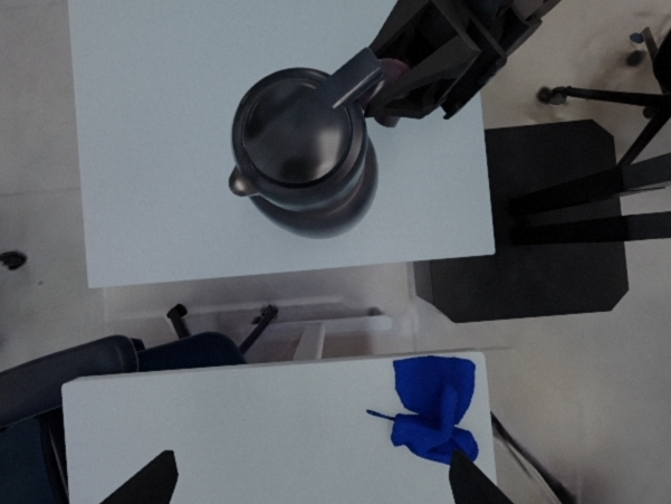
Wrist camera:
distance from camera to the spot at pixel 268,319? [mm]
Answer: 1054
What margin of depth does the spot at pixel 448,381 have over the dark grey thermos jug at pixel 360,180? [mm]
Answer: 130
Depth-wise, the spot at pixel 559,295 or the blue cloth at pixel 447,390: which comes first?
Answer: blue cloth at pixel 447,390
Where along the depth axis is the spot at pixel 327,182, counting from the camera? [mm]
Answer: 186
the depth at the spot at pixel 243,164? [mm]
Answer: 186
